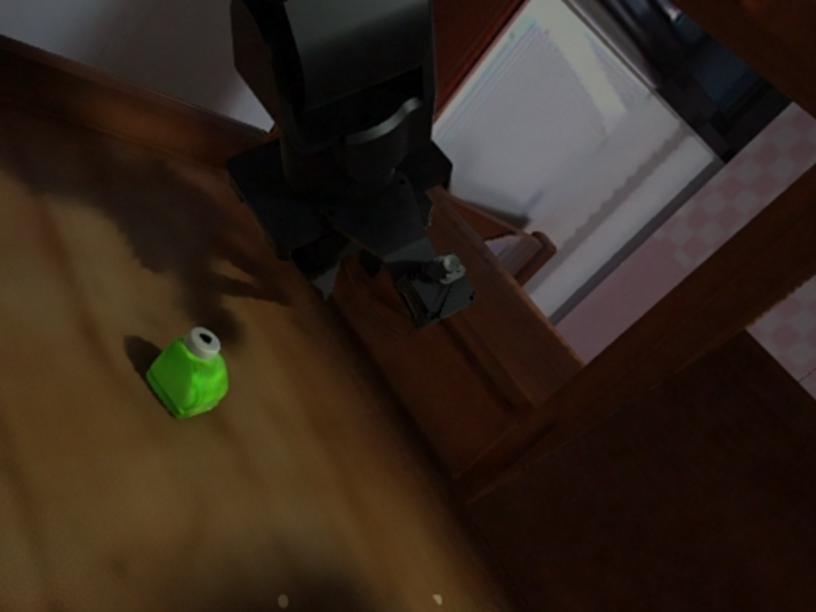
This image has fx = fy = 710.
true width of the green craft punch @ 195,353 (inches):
1.3
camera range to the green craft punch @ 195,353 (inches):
12.4
